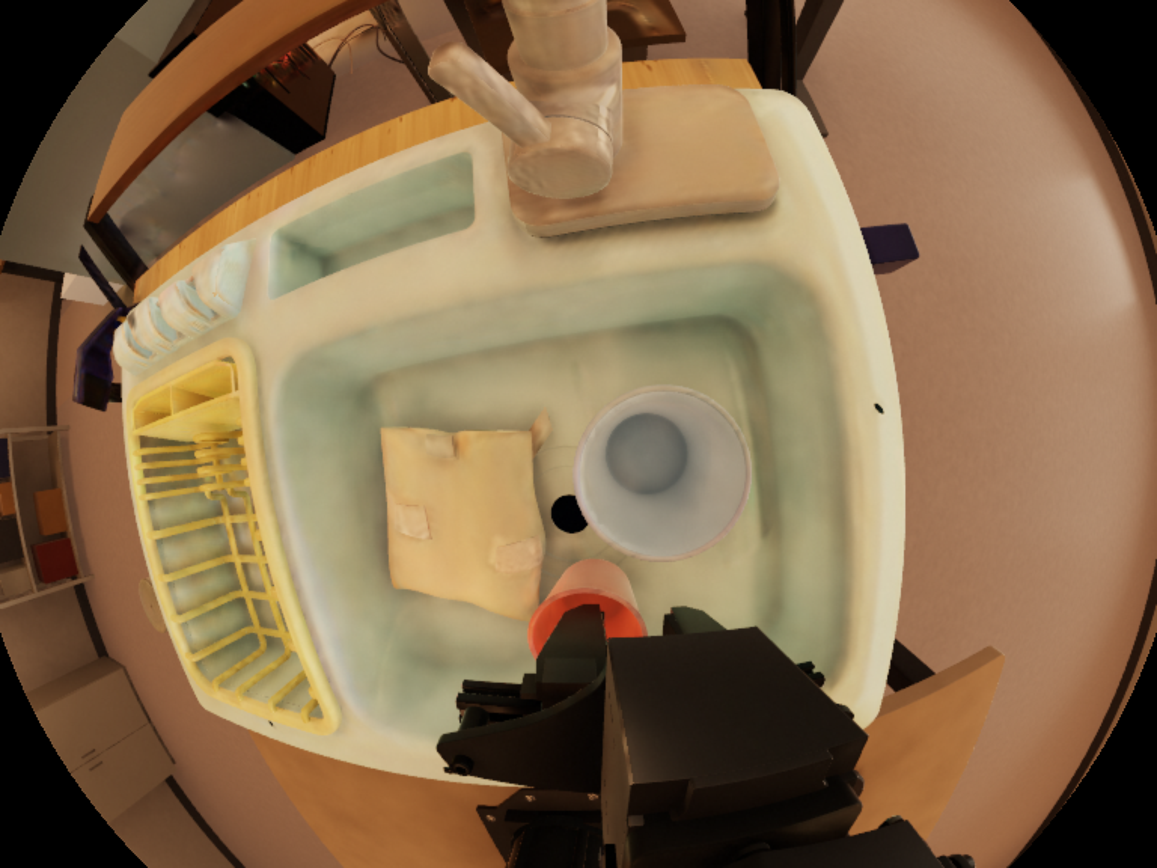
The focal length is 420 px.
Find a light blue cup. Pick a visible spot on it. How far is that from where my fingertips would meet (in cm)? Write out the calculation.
Where the fingertips would meet: pixel (631, 634), depth ≈ 13.7 cm
Light blue cup: pixel (650, 472), depth ≈ 17.8 cm
Forward = object depth − fingertip depth = 17.8 − 13.7 = 4.1 cm
Right of the fingertips ≈ 1.2 cm
Down from the fingertips ≈ -5.5 cm
Straight-line distance = √(forward² + right² + down²) = √(4.1² + 1.2² + (-5.5)²) = 7.0 cm
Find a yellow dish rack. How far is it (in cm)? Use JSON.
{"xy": [201, 413], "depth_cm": 13.8}
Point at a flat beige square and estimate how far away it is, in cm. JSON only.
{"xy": [479, 520], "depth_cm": 16.9}
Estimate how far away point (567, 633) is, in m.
0.115
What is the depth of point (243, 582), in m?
0.194
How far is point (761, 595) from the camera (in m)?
0.178
